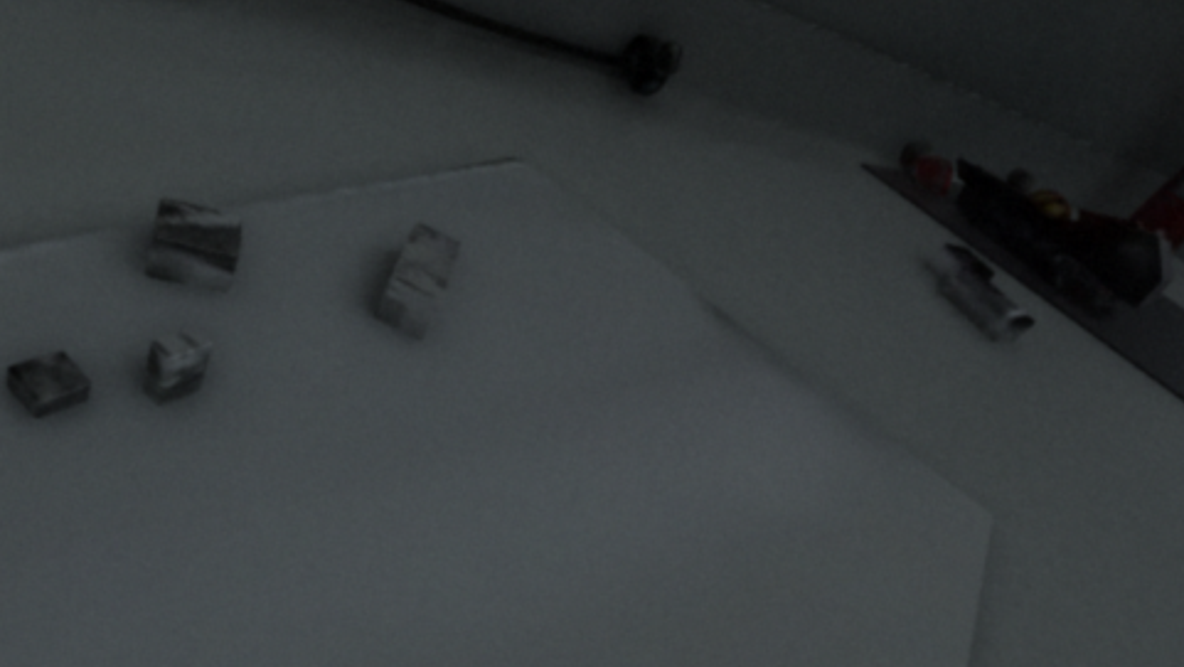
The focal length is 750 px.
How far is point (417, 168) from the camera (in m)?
0.385
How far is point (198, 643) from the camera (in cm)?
16.5
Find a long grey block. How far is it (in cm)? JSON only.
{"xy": [412, 306], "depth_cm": 26.4}
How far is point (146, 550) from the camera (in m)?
0.175
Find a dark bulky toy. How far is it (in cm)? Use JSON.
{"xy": [1064, 247], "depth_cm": 76.1}
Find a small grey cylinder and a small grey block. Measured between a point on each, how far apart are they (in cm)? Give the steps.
Small grey cylinder: pixel (993, 311), depth ≈ 56.9 cm
Small grey block: pixel (176, 358), depth ≈ 19.6 cm
Offset in the image plane ≈ 45.8 cm
Depth offset = 56.9 - 19.6 = 37.3 cm
Total distance = √(offset in the image plane² + depth offset²) = √(45.8² + 37.3²) = 59.1 cm
